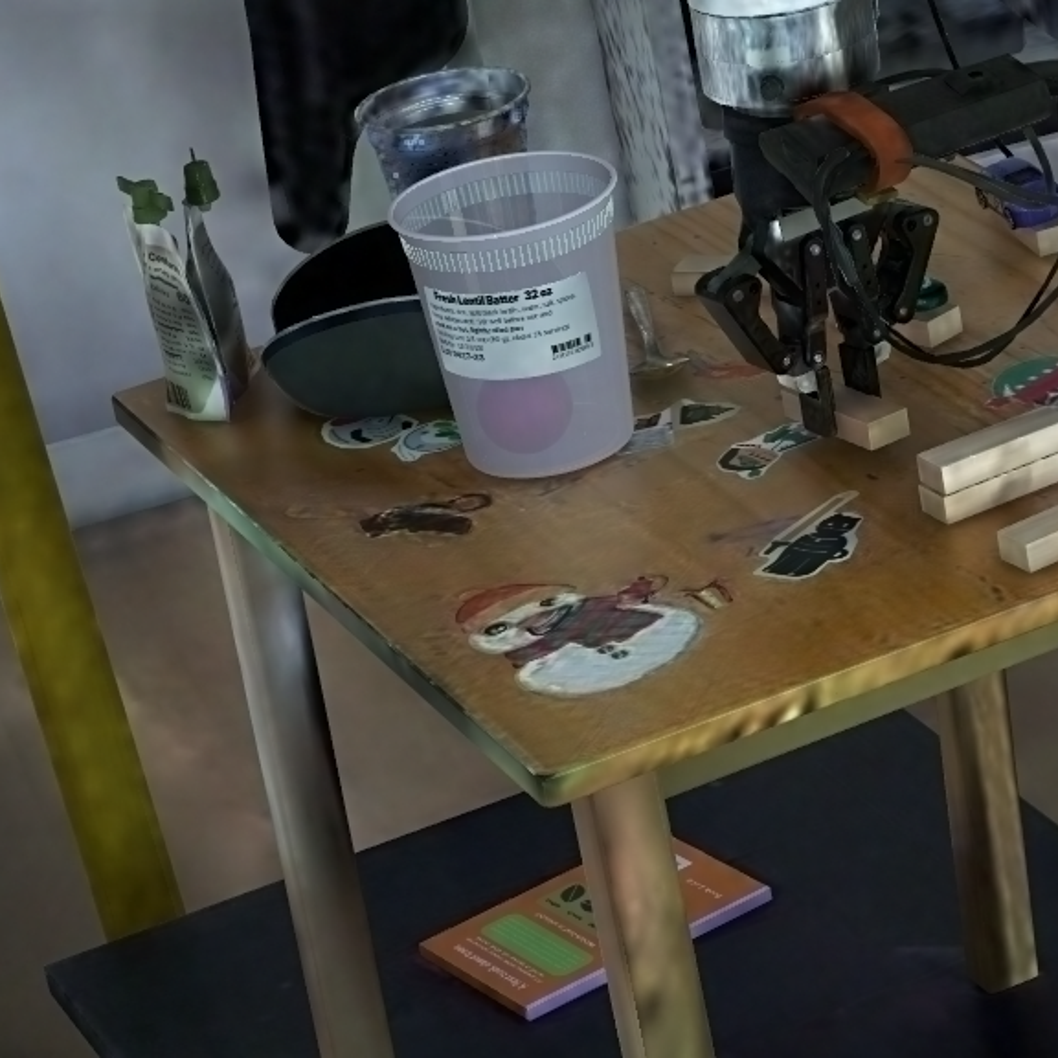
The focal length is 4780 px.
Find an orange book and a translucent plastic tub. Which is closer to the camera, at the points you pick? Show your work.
Orange book: pixel (562, 948), depth ≈ 307.6 cm
Translucent plastic tub: pixel (500, 241), depth ≈ 236.1 cm
Comparison: 236.1 < 307.6
Answer: translucent plastic tub
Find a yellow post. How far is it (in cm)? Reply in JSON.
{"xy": [22, 480], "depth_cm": 345.2}
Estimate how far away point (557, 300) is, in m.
2.384
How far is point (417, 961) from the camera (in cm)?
311.0
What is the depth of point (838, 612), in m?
2.231
